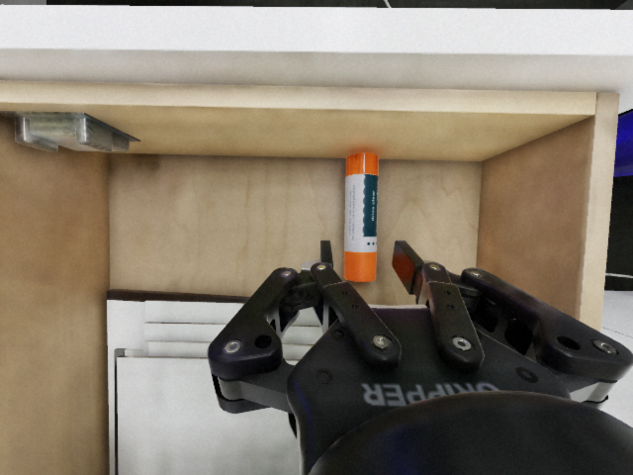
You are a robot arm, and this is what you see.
1. Give me the range from the camera to the glue stick at <357, 168>. Report lengths in centimetres.
17.8 centimeters
2. Could you tell me how far apart the point at <378, 88> and the glue stick at <357, 168> really are? Report lengths in centimetres.
6.3 centimeters
3. Determine the distance from the point at <39, 427> to the point at <610, 131>. Report lengths in centimetres.
40.1 centimeters
4. Please tell me the depth of the point at <39, 427> as seen from the camera. Report lengths in centimetres.
15.8 centimeters
5. Measure the straight-line distance from the point at <380, 291> to the point at <9, 299>. Report lengths in centimetres.
26.1 centimeters
6. farther from camera: the point at <9, 299> or the point at <378, 88>?
The point at <9, 299>
